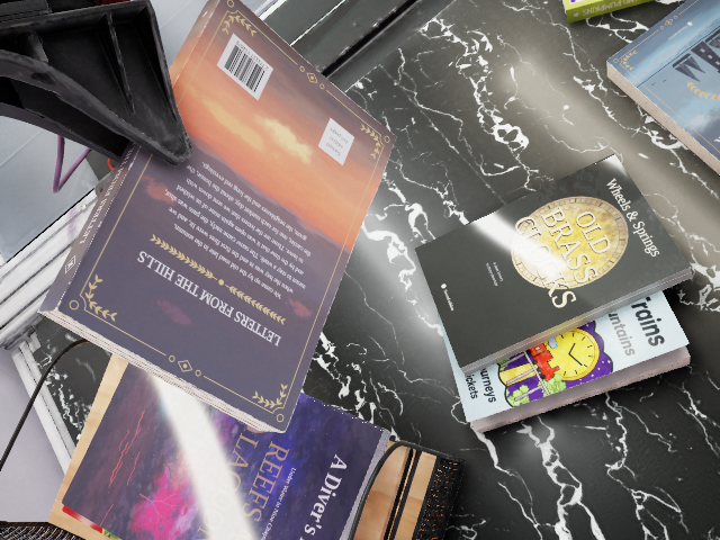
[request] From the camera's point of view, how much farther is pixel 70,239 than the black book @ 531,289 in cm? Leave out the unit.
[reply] 25.5
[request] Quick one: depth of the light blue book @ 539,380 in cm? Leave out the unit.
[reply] 68.0
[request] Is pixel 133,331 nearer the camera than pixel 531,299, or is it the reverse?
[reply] pixel 133,331
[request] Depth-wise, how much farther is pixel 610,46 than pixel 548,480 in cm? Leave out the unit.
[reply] 11.2
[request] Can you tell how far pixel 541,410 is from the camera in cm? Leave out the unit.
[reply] 70.1
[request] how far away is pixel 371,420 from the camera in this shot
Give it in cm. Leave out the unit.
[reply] 76.7
